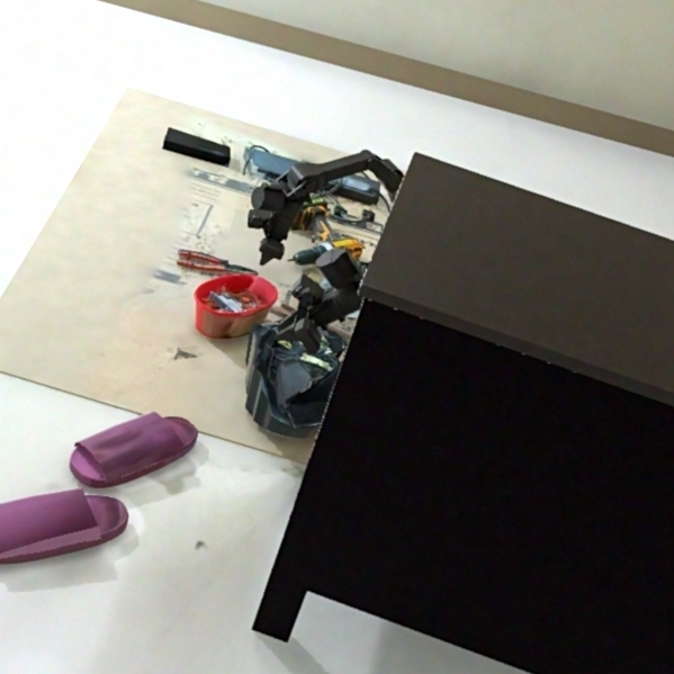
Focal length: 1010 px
What's the camera's distance to the black rectangular block at (218, 153)? I need it in centimetres. Digits only.
309
Nearer to camera: the purple slipper at (75, 529), or the red plastic container at (203, 318)?
purple slipper
Depth check: is point (468, 55) in front of point (74, 209) from the camera's point of view?
No.
Of point (533, 98) and point (165, 389), which sits deeper in the scene?
point (533, 98)
The black rectangular block at (218, 153) is how far from point (305, 252)? I need it in centimetres. Digits only.
58
Let me know the depth of point (305, 252). I need it in centimetres. Digits only.
271
